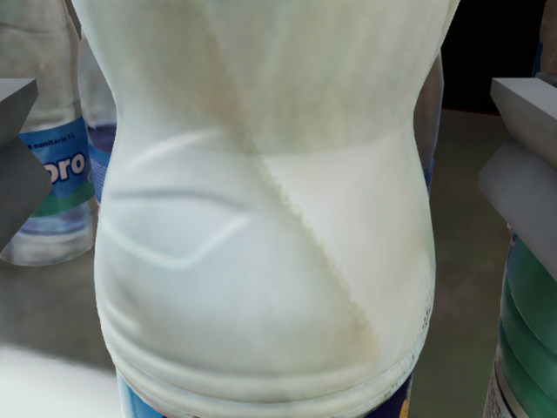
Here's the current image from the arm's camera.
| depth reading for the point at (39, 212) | 0.35 metres. |
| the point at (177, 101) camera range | 0.10 metres. |
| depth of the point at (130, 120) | 0.11 metres. |
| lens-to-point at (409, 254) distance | 0.12 metres. |
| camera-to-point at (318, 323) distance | 0.11 metres. |
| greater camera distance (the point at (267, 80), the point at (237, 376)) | The point at (237, 376). |
